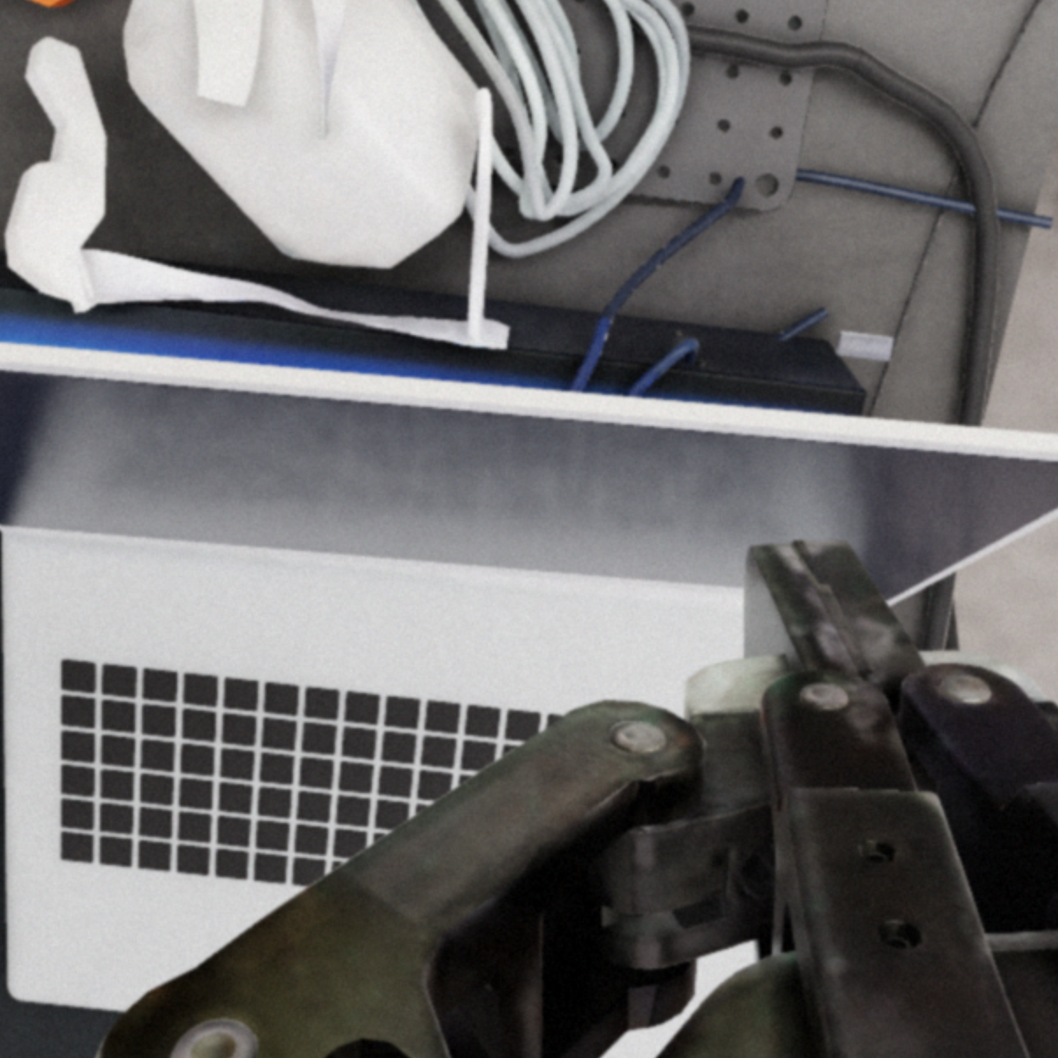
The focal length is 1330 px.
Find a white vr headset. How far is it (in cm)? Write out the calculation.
Pixel: (311, 50)
Endpoints: (28, 81), (490, 122)
Size in pixels = √((490 - 28)² + (122 - 81)²) = 464 px
Physical size ≈ 20.1 cm
Depth = focal length × physical size / size in pixels = 1330 × 20.1 / 464 = 57.6 cm
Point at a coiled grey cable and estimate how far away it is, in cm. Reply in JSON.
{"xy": [504, 28], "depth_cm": 60.2}
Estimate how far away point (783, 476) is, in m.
0.398
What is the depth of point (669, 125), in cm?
63.2
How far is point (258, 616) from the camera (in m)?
0.610
